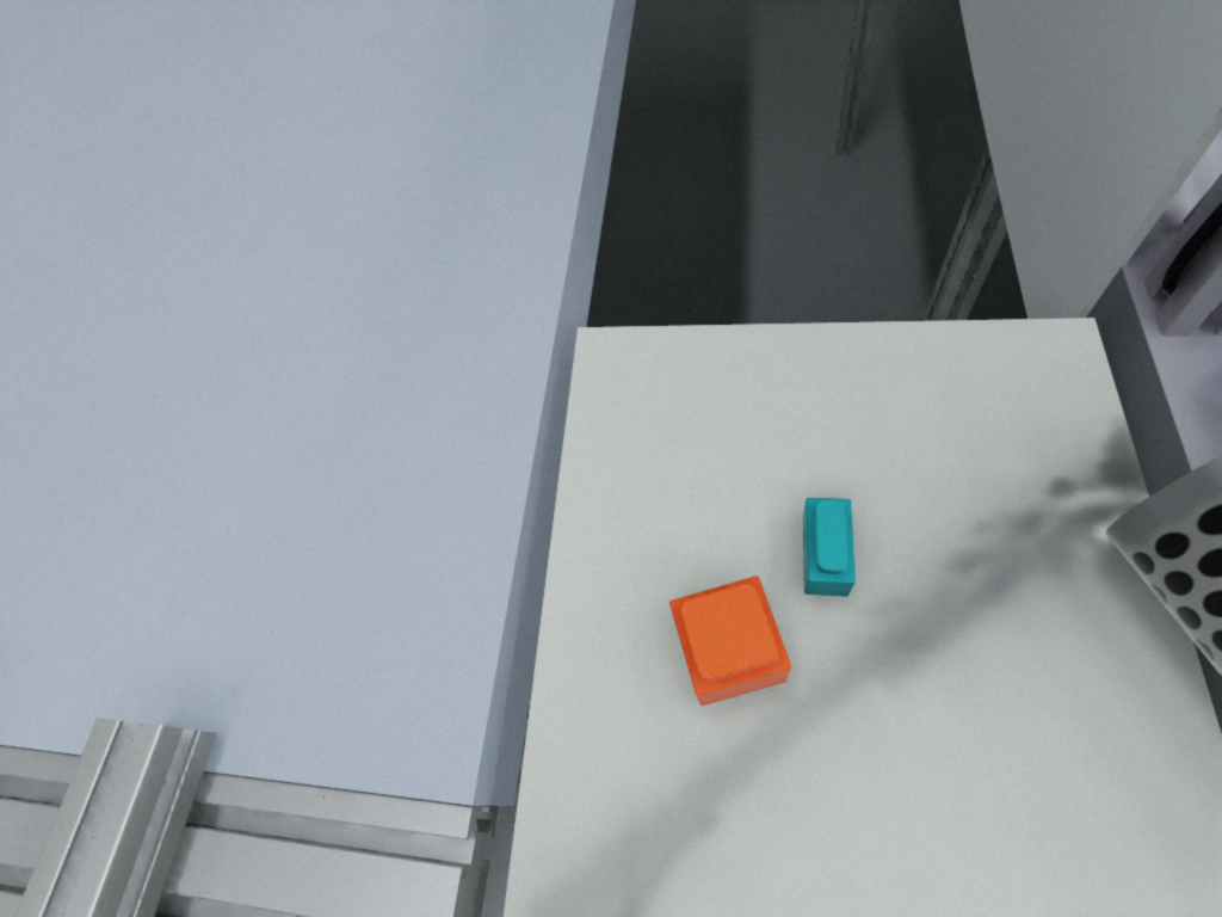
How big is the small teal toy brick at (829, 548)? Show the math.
Real span ≈ 3.6 cm
Edges: (829, 498), (829, 595)
Apparent span = 595 - 498 = 97 px
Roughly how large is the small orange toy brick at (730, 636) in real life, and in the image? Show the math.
Real span ≈ 3.9 cm
Edges: (716, 587), (747, 693)
Apparent span = √((747 - 716)² + (693 - 587)²) = 110 px
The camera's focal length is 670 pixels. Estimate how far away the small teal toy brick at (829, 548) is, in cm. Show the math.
Depth = focal length × real span / apparent span = 670 × 3.6 / 97 = 24.9 cm
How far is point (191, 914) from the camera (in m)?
0.252
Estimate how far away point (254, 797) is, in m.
0.259
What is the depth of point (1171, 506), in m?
0.191
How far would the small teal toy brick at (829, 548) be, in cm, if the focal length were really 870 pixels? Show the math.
Depth = focal length × real span / apparent span = 870 × 3.6 / 97 = 32.3 cm
